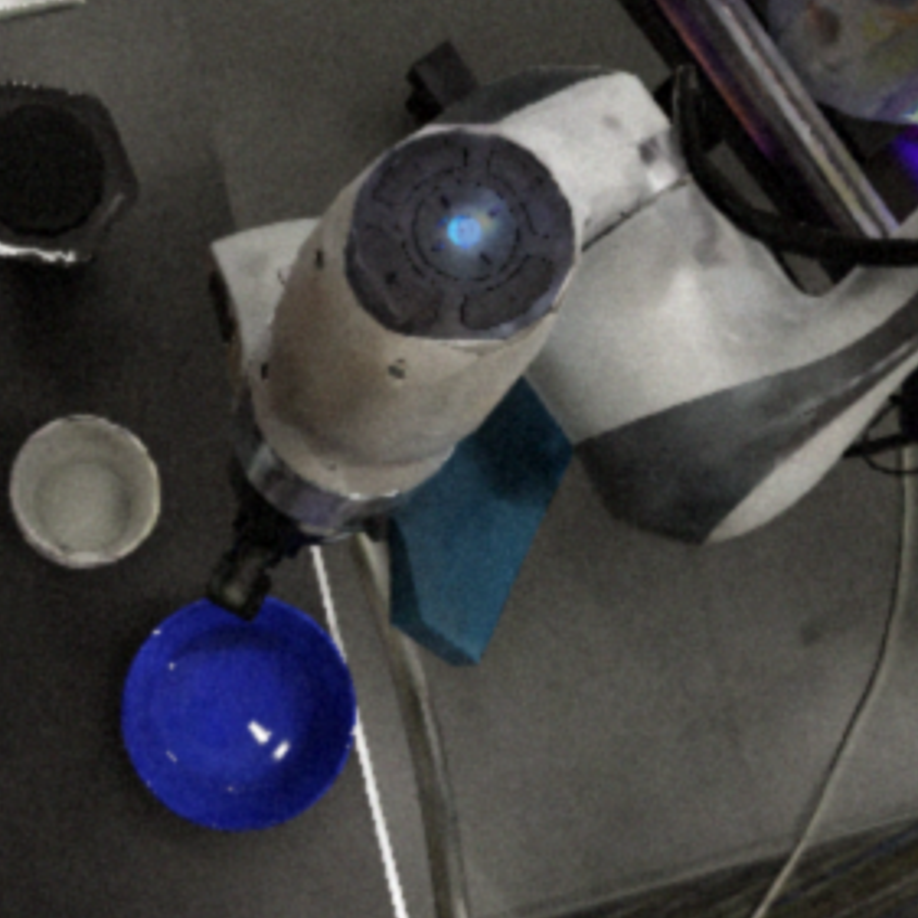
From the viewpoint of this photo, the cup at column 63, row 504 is 83.4 centimetres away.
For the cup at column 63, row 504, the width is 8.3 centimetres.
